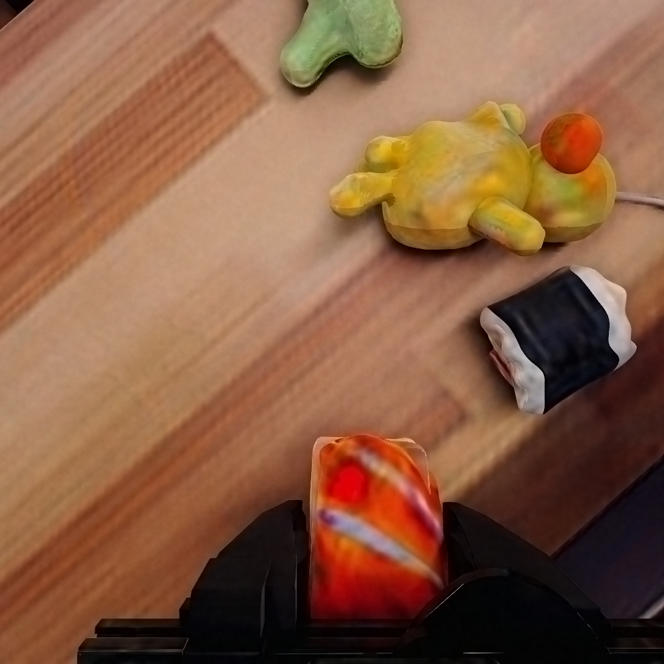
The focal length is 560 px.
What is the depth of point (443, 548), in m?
0.117
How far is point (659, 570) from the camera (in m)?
0.140
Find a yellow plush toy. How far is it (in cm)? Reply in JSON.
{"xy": [519, 186], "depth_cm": 15.2}
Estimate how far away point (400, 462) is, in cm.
11.5
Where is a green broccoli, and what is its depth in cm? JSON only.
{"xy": [376, 38], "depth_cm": 16.1}
